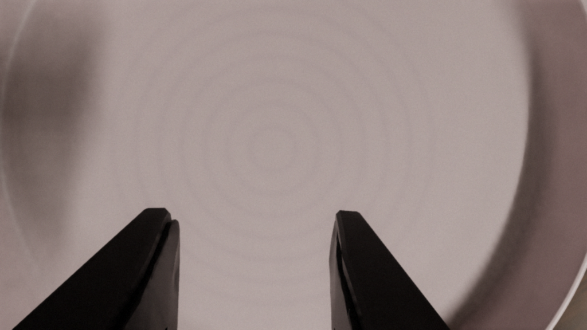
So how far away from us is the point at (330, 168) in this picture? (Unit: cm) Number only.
17.6

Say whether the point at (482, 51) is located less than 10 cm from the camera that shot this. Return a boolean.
false

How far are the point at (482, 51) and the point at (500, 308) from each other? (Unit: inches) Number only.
3.1

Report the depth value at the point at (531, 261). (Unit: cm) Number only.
17.5

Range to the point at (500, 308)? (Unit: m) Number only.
0.177

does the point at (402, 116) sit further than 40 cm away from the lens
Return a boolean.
false

